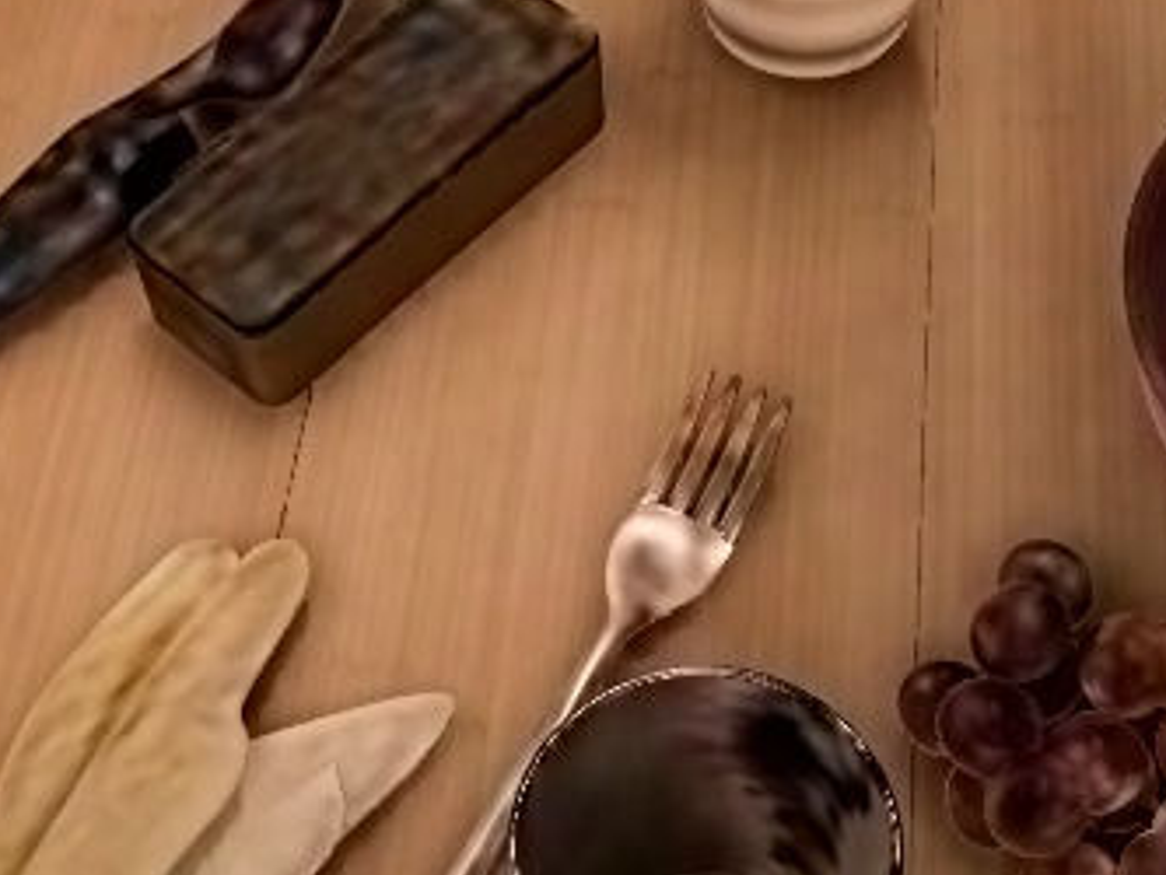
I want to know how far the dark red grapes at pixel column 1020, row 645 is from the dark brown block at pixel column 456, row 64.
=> ~20.5cm
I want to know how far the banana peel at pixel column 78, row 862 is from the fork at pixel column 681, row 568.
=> ~14.7cm
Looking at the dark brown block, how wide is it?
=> ~5.8cm
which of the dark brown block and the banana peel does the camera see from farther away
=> the dark brown block
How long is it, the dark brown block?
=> ~12.7cm
